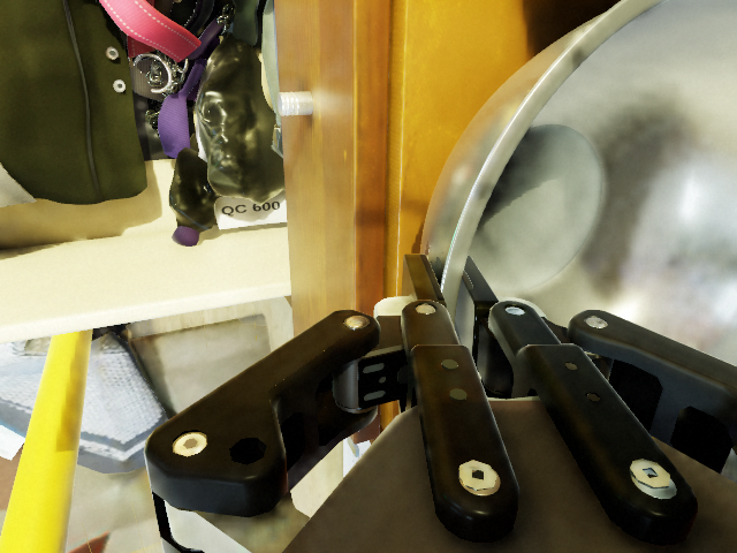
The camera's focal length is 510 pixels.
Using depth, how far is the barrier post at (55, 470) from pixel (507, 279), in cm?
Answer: Close to 60.0cm.
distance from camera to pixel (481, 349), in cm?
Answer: The camera is 13.6cm from pixel (481, 349).
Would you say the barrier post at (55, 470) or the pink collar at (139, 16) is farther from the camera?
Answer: Probably the barrier post.
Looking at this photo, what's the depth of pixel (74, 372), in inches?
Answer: Around 30.8in.
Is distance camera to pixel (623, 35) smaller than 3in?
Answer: no
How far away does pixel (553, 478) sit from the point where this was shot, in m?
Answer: I'd estimate 0.081m.
